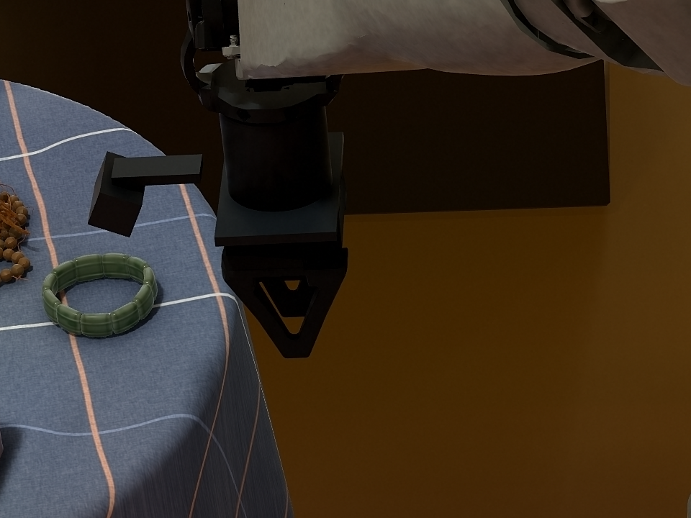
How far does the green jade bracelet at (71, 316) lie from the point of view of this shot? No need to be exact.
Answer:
6 feet.
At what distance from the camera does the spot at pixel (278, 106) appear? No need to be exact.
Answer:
6 feet.
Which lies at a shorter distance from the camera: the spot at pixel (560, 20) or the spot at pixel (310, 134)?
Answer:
The spot at pixel (560, 20).
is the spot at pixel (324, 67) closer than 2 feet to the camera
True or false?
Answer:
False.
